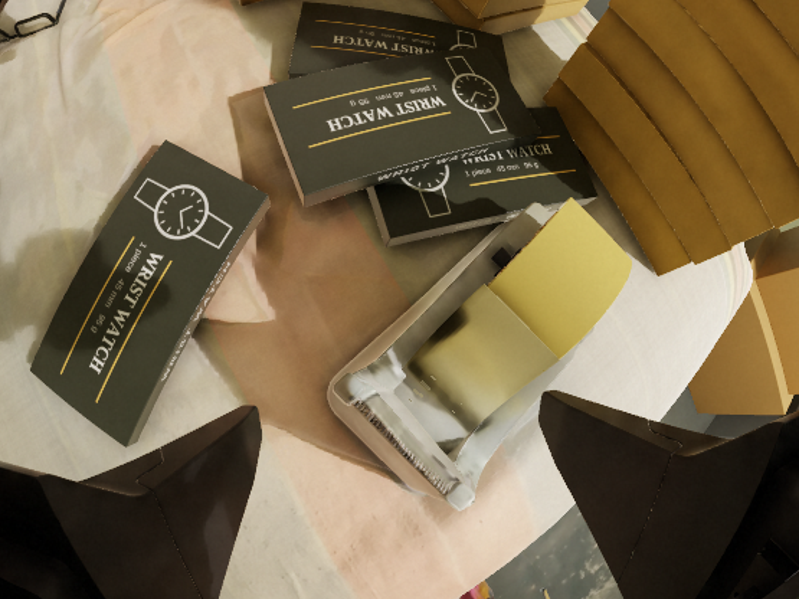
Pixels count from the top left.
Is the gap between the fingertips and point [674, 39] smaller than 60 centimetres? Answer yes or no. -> Yes.
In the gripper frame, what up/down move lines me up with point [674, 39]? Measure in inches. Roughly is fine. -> 8 inches up.
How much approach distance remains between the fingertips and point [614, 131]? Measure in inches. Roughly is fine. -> About 8 inches.
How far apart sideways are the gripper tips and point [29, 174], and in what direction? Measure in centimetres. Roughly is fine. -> 31 centimetres left.
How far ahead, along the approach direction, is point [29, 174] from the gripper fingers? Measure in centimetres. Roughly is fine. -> About 18 centimetres.
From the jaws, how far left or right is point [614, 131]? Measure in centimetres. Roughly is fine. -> 20 centimetres right.
